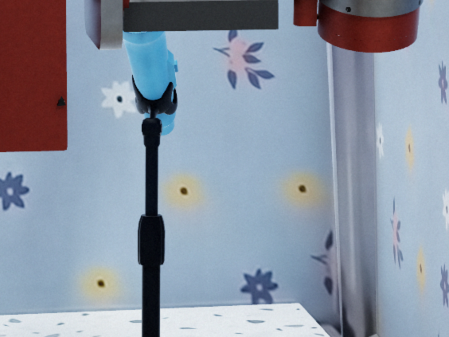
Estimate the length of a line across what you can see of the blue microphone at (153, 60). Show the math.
Actual size ≈ 3.9 cm
Edge pixels: (130, 67), (173, 55)
Size in the image = √((173 − 130)² + (67 − 55)²) = 45 px
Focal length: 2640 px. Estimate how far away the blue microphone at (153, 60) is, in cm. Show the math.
Distance from the camera = focal length × actual size / size in the image = 2640 × 3.9 / 45 = 228.8 cm
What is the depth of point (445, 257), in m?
2.329
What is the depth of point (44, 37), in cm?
179.0
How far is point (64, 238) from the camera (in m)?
2.628
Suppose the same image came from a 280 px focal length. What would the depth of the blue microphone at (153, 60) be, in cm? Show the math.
Distance from the camera = focal length × actual size / size in the image = 280 × 3.9 / 45 = 24.3 cm
